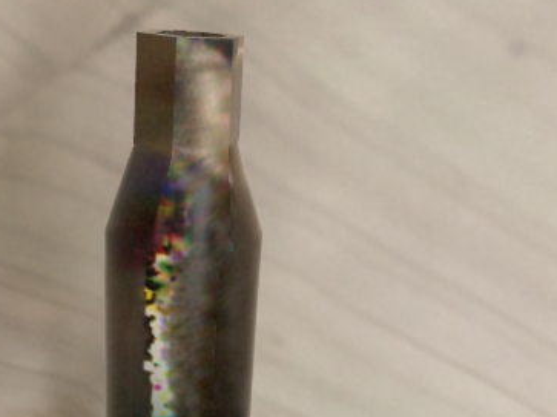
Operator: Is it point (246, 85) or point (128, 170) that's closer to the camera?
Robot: point (128, 170)
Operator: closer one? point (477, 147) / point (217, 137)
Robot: point (217, 137)
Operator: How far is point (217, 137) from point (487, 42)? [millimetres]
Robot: 107
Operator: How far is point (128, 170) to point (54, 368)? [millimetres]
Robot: 110
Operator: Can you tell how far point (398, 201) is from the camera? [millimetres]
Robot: 178
